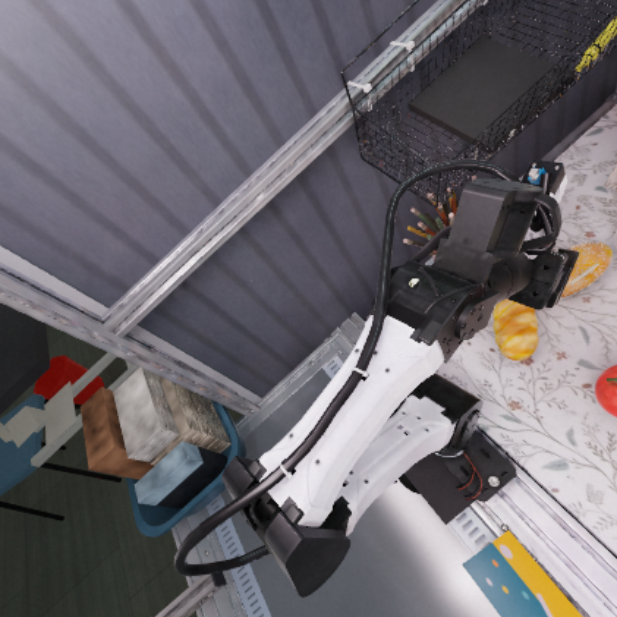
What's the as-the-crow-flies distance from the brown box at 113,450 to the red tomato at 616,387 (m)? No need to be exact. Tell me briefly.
~0.76 m
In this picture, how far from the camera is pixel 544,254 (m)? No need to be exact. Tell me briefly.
It's 0.41 m away.
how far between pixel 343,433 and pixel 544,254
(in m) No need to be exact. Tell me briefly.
About 0.29 m, straight-line.
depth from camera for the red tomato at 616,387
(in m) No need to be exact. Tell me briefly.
0.47 m or so.
